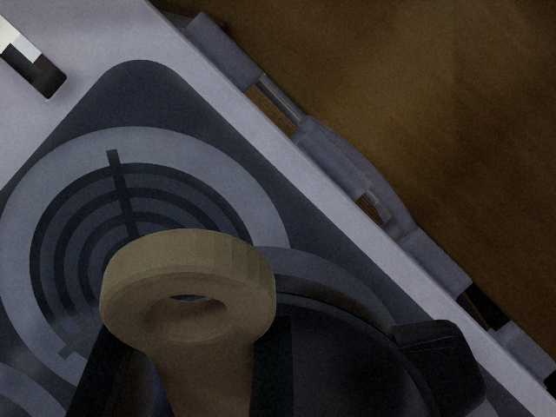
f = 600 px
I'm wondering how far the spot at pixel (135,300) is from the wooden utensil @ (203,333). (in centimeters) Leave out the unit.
1.6
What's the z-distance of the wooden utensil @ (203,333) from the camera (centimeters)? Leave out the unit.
10.3
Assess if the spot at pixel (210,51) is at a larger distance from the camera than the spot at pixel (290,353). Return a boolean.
true
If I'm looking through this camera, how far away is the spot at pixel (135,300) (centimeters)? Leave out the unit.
9.1
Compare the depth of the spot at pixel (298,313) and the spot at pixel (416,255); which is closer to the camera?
spot at pixel (298,313)
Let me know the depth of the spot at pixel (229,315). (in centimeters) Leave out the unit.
9.9
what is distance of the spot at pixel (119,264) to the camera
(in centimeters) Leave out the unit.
9.1
